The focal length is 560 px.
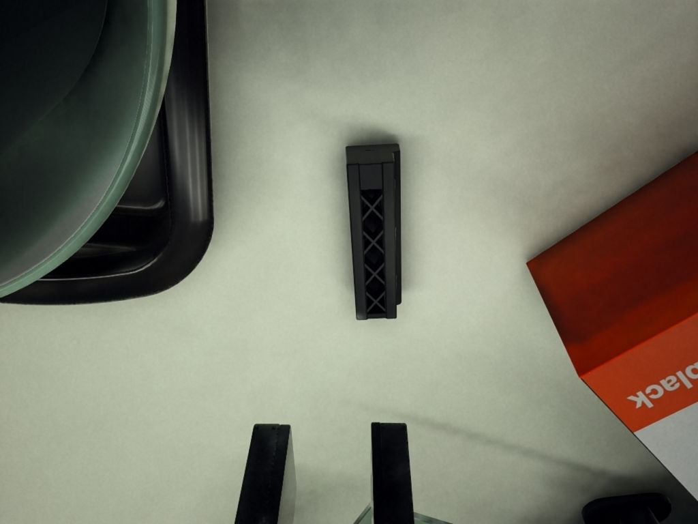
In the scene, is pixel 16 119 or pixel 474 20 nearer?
pixel 16 119

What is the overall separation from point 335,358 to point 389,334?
0.03 m

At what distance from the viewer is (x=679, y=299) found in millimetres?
165

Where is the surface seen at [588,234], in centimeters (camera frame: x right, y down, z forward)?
(9.0, -1.0, 21.0)

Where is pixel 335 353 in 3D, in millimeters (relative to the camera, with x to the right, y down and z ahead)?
(-6, 42, 254)

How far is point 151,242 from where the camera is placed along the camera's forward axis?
19.9 centimetres

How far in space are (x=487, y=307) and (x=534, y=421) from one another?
0.259 feet

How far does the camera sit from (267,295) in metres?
0.24

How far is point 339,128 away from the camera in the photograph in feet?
0.65

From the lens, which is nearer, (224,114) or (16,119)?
(16,119)

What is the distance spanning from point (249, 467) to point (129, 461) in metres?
0.23

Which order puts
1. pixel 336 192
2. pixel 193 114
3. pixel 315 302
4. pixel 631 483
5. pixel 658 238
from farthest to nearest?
pixel 631 483 > pixel 315 302 > pixel 336 192 > pixel 658 238 > pixel 193 114

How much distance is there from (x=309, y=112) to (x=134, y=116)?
0.239 ft

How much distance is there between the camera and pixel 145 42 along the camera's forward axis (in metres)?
0.14

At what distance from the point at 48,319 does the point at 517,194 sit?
0.669 ft

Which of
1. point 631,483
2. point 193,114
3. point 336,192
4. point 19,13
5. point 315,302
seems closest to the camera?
point 19,13

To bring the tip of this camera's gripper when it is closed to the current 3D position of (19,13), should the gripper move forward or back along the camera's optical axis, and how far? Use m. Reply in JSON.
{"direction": "back", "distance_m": 0.018}

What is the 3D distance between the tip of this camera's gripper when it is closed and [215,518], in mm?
247

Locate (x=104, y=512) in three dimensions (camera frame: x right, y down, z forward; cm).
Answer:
(-14.1, 14.4, 32.2)

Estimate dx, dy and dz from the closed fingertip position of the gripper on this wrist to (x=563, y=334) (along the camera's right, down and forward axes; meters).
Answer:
(0.076, -0.016, 0.072)

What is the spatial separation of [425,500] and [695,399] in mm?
177

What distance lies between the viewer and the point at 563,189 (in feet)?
0.68

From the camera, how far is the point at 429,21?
0.18 m

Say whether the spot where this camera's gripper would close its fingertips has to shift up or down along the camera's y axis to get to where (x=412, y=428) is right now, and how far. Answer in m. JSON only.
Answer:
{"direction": "down", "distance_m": 0.043}

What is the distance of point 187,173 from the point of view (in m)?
0.17

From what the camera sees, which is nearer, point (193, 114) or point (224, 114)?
point (193, 114)

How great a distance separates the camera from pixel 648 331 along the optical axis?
0.17 m
